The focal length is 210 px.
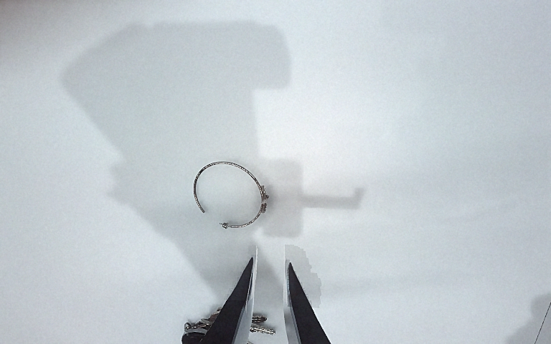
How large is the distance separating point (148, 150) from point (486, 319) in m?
0.32

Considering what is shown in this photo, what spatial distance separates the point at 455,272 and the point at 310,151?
0.16m

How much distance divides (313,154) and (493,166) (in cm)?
11.2

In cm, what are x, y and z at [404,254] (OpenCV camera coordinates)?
(10.2, 6.4, 16.6)

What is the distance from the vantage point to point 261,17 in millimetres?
112

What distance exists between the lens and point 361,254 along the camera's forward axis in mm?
170

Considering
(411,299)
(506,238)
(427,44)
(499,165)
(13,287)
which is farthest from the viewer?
(13,287)

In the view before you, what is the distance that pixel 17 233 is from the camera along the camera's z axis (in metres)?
0.19

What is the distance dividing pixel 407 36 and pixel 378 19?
1.8cm

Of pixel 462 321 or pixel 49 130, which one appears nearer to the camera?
pixel 49 130

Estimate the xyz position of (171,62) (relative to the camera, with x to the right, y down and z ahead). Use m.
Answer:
(-0.061, -0.064, 0.124)

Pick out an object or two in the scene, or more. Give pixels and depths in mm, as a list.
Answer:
- silver hoop [261, 188]: 145 mm

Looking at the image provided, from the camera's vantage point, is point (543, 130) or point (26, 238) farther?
point (26, 238)

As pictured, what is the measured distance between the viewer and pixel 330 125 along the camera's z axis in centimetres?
13.1

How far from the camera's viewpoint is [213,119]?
5.34 inches

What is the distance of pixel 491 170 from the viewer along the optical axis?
134 mm

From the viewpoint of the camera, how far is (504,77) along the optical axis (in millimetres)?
114

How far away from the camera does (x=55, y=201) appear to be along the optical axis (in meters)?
0.17
